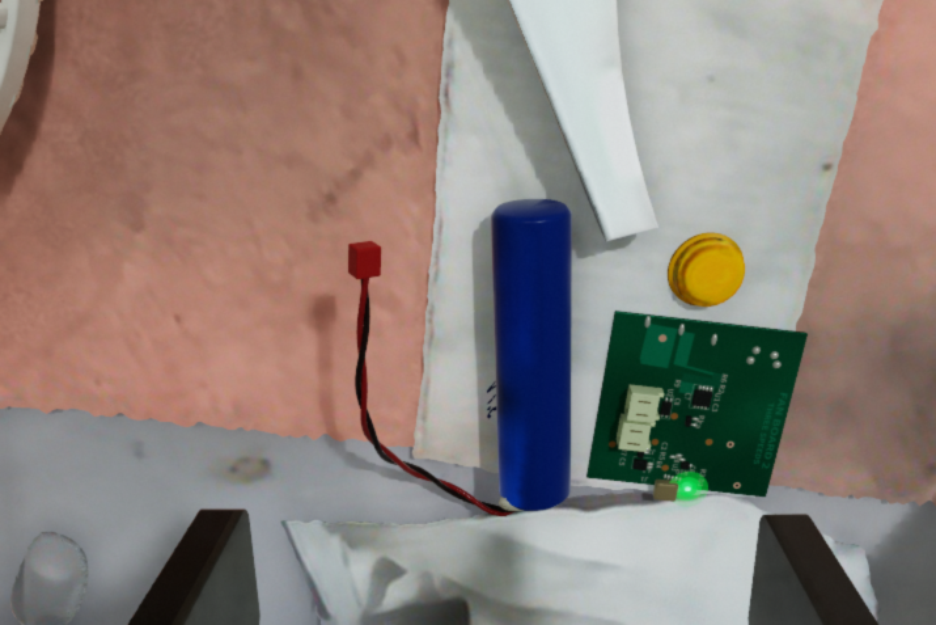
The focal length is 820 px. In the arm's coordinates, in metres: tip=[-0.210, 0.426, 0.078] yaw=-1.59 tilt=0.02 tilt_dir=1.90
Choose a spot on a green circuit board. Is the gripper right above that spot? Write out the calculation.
Green circuit board: pixel (655, 413)
Where the gripper would land: (506, 375)
Error right in the image: about 0.037 m
Error up in the image: about -0.014 m
Image right, in the arm's axes = (cos(yaw), sin(yaw)) = (cos(-1.59), sin(-1.59)) = (-0.019, -1.000)
Image up, in the arm's axes = (-sin(yaw), cos(yaw)) = (1.000, -0.019)
Move = error right * image right + error up * image up = 0.037 * (-0.019, -1.000) + (-0.014) * (1.000, -0.019) = (-0.015, -0.037) m
Goal = tip + move = (-0.210, 0.426) + (-0.015, -0.037) = (-0.225, 0.389) m
Length of the move = sqrt((-0.015)^2 + (-0.037)^2) = 0.040 m
Lined up (within 0.02 m)? 0.040 >= 0.02, so no
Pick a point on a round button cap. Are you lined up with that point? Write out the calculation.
Round button cap: pixel (721, 262)
Where the gripper would land: (506, 375)
Error right in the image: about 0.052 m
Error up in the image: about 0.024 m
Image right, in the arm's axes = (cos(yaw), sin(yaw)) = (cos(-1.59), sin(-1.59)) = (-0.019, -1.000)
Image up, in the arm's axes = (-sin(yaw), cos(yaw)) = (1.000, -0.019)
Move = error right * image right + error up * image up = 0.052 * (-0.019, -1.000) + 0.024 * (1.000, -0.019) = (0.023, -0.052) m
Goal = tip + move = (-0.210, 0.426) + (0.023, -0.052) = (-0.187, 0.374) m
Length of the move = sqrt(0.023^2 + (-0.052)^2) = 0.057 m
Lined up (within 0.02 m)? 0.057 >= 0.02, so no
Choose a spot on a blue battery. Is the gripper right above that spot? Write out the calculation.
Blue battery: pixel (537, 439)
Where the gripper would land: (506, 375)
Error right in the image: about 0.007 m
Error up in the image: about -0.016 m
Image right, in the arm's axes = (cos(yaw), sin(yaw)) = (cos(-1.59), sin(-1.59)) = (-0.019, -1.000)
Image up, in the arm's axes = (-sin(yaw), cos(yaw)) = (1.000, -0.019)
Move = error right * image right + error up * image up = 0.007 * (-0.019, -1.000) + (-0.016) * (1.000, -0.019) = (-0.016, -0.007) m
Goal = tip + move = (-0.210, 0.426) + (-0.016, -0.007) = (-0.226, 0.419) m
Length of the move = sqrt((-0.016)^2 + (-0.007)^2) = 0.017 m
Lined up (within 0.02 m)? 0.017 < 0.02, so yes
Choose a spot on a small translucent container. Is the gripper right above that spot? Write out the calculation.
Small translucent container: pixel (53, 594)
Where the gripper would land: (506, 375)
Error right in the image: about -0.130 m
Error up in the image: about -0.077 m
Image right, in the arm's axes = (cos(yaw), sin(yaw)) = (cos(-1.59), sin(-1.59)) = (-0.019, -1.000)
Image up, in the arm's axes = (-sin(yaw), cos(yaw)) = (1.000, -0.019)
Move = error right * image right + error up * image up = -0.130 * (-0.019, -1.000) + (-0.077) * (1.000, -0.019) = (-0.075, 0.131) m
Goal = tip + move = (-0.210, 0.426) + (-0.075, 0.131) = (-0.285, 0.557) m
Length of the move = sqrt((-0.075)^2 + 0.131^2) = 0.151 m
Lined up (within 0.02 m)? 0.151 >= 0.02, so no
